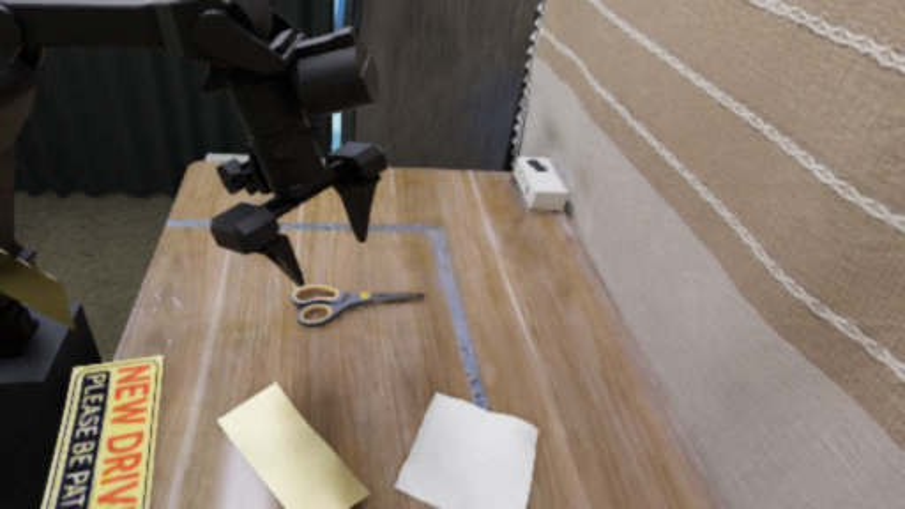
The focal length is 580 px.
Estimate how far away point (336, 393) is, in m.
0.745
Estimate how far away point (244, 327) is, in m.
0.813
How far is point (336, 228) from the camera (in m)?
1.023
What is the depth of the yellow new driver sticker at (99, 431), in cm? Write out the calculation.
Actual size: about 10.7 cm
Opposite edges: (60, 428), (155, 437)
Apparent size = sqrt((155 - 60)^2 + (437 - 428)^2) = 95 px
Depth = focal length * actual size / apparent size = 580 * 10.7 / 95 = 65.3 cm
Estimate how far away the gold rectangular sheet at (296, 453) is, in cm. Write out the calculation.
Actual size: about 7.6 cm
Opposite edges: (265, 481), (317, 436)
Apparent size = sqrt((317 - 265)^2 + (481 - 436)^2) = 69 px
Depth = focal length * actual size / apparent size = 580 * 7.6 / 69 = 63.9 cm
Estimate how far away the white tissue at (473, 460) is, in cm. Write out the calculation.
Actual size: about 14.4 cm
Opposite edges: (415, 442), (531, 479)
Apparent size = sqrt((531 - 415)^2 + (479 - 442)^2) = 122 px
Depth = focal length * actual size / apparent size = 580 * 14.4 / 122 = 68.5 cm
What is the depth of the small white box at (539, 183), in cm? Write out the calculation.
Actual size: about 8.5 cm
Opposite edges: (521, 193), (558, 174)
Apparent size = sqrt((558 - 521)^2 + (193 - 174)^2) = 42 px
Depth = focal length * actual size / apparent size = 580 * 8.5 / 42 = 117.4 cm
